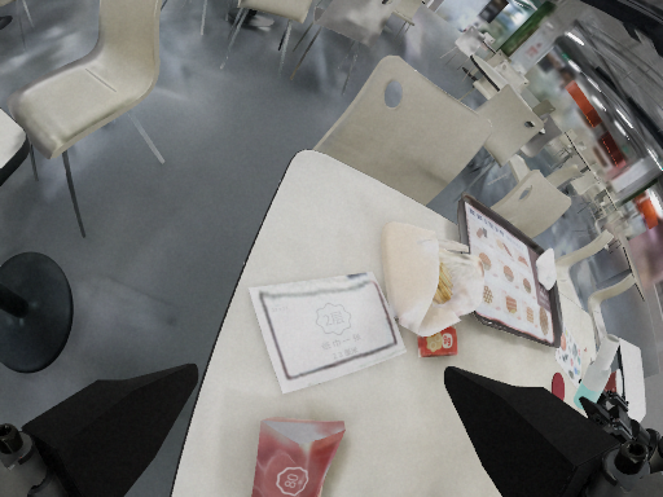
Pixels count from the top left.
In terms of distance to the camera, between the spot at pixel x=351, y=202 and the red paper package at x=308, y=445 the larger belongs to the spot at pixel x=351, y=202.
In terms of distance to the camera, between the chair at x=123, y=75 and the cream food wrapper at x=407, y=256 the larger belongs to the chair.
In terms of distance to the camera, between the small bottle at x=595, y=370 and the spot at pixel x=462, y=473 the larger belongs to the spot at pixel x=462, y=473.
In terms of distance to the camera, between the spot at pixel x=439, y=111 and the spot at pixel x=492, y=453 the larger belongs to the spot at pixel x=439, y=111.
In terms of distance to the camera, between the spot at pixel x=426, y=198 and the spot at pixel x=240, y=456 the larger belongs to the spot at pixel x=426, y=198.
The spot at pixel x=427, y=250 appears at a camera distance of 37.6cm.
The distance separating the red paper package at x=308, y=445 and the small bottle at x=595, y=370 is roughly 34.3cm.
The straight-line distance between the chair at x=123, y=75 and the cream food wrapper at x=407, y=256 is 106.3cm.
